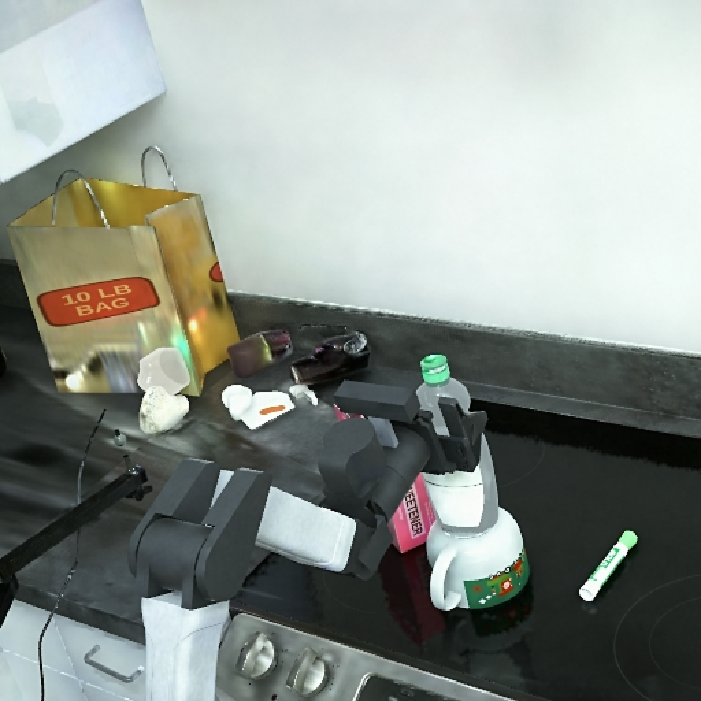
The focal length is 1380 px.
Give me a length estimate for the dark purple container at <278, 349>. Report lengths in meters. Approximately 0.11 m.
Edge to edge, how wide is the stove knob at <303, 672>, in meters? 0.05 m wide.
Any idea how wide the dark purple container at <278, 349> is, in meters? Approximately 0.06 m.
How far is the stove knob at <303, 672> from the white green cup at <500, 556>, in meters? That's roughly 0.27 m.
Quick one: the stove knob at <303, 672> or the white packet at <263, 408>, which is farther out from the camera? My answer is the white packet.
